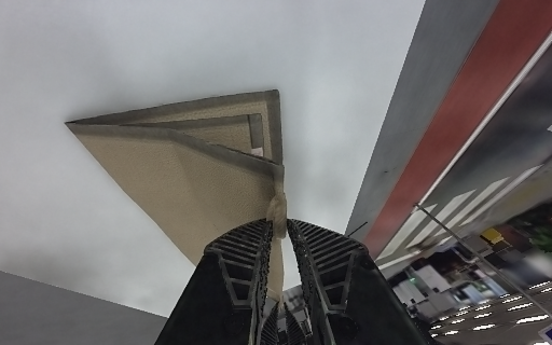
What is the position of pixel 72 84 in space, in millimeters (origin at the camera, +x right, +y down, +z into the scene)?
(-170, -73, 137)

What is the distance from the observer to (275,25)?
0.151m

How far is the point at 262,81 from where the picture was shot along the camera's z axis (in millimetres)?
177

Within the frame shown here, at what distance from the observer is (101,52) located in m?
0.131

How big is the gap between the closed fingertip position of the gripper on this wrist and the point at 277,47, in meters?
0.163

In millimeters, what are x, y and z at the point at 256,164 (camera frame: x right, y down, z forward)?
(-12, -5, 98)

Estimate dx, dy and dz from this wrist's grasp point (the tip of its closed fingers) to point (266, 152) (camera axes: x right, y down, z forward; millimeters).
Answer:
(-17, -61, 113)

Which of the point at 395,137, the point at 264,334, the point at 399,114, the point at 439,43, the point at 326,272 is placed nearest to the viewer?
the point at 326,272

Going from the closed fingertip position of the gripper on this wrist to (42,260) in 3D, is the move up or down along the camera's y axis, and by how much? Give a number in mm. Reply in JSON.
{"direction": "down", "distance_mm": 95}

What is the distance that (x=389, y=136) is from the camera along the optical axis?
149.1 cm

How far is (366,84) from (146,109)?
10.05 inches

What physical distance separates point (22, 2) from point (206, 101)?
4.68 inches

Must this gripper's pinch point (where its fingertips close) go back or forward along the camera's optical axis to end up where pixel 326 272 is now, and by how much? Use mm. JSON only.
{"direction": "back", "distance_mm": 55}

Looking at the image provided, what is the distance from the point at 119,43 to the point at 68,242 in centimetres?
28.3

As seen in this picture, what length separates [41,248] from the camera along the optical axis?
0.228m

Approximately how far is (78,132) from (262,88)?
17.7 centimetres

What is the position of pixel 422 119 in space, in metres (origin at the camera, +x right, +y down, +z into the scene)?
(1.312, -0.479, 1.479)

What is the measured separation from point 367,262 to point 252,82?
0.182m

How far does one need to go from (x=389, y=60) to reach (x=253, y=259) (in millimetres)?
267

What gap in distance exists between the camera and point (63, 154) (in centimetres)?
16.6

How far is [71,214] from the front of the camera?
209mm

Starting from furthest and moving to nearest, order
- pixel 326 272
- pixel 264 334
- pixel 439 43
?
pixel 439 43
pixel 264 334
pixel 326 272

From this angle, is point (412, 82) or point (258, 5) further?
point (412, 82)

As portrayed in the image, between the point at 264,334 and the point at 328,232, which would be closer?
the point at 328,232

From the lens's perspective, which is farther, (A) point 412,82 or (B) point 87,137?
(A) point 412,82

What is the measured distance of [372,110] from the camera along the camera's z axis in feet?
0.800

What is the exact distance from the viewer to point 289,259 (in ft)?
1.667
